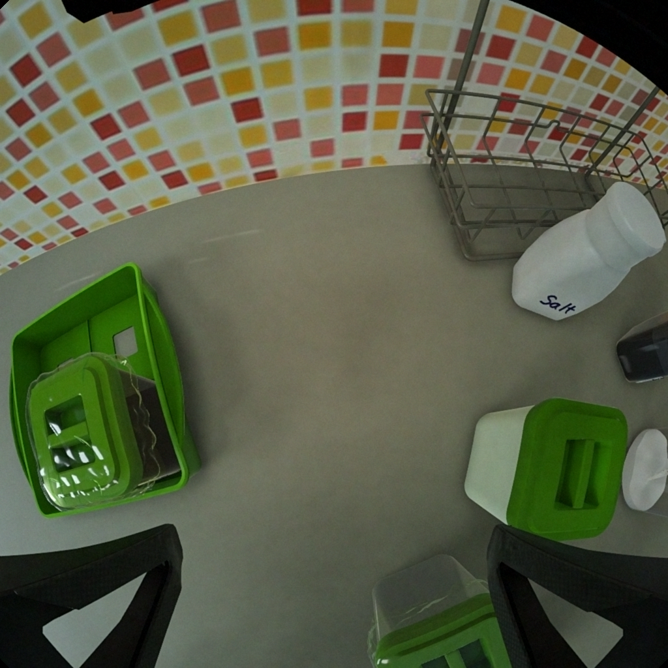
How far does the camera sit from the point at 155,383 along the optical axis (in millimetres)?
173

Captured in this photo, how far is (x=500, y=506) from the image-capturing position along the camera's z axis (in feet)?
0.431

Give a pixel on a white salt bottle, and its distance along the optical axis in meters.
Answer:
[555,263], 0.162 meters

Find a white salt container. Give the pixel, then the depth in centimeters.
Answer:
[497, 479], 14.4 centimeters

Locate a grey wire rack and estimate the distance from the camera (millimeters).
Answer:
(466, 254), 226 millimeters

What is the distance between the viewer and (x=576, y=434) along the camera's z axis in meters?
0.116

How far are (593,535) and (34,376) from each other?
1.378 feet

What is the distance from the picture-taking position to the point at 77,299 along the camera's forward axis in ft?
0.639

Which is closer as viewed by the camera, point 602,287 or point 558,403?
point 558,403

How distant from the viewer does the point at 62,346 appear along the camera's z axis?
0.706ft

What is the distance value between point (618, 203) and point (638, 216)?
17 millimetres

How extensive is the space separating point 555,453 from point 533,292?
12.0 cm

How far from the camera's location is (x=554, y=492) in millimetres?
109

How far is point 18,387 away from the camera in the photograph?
176mm

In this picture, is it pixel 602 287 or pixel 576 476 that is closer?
pixel 576 476

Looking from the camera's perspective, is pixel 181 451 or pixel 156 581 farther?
pixel 181 451

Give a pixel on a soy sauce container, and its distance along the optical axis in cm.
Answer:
(104, 409), 11.8 cm

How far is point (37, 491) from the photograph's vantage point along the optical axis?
15.4 cm

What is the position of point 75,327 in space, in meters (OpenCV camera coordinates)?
(-0.227, -0.006, 0.219)

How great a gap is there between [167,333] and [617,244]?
0.265m

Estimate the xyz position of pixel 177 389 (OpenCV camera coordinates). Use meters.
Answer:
(-0.093, 0.033, 0.173)
